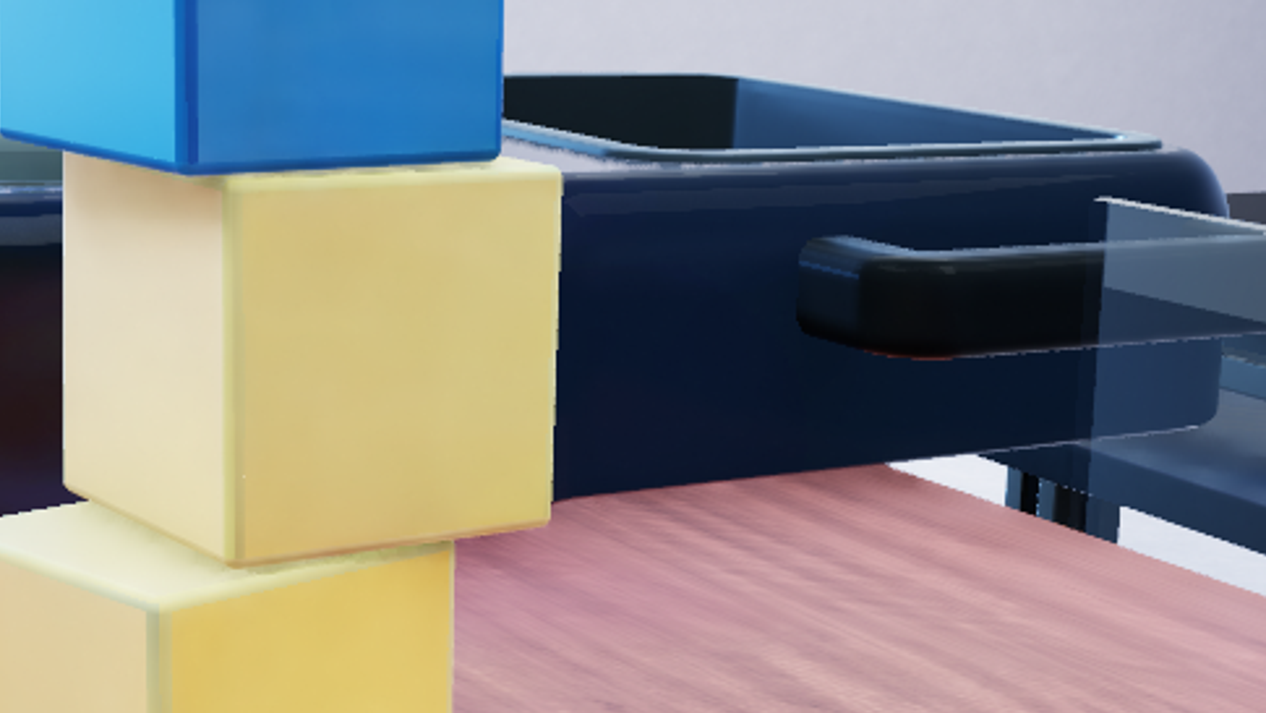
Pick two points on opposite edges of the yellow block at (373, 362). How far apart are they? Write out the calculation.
Physical span ≈ 4.1 cm
Edges: (62, 359), (555, 365)
Apparent span = √((555 − 62)² + (365 − 359)²) = 493 px
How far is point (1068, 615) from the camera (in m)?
0.298
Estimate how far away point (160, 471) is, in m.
0.198
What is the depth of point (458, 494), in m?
0.202
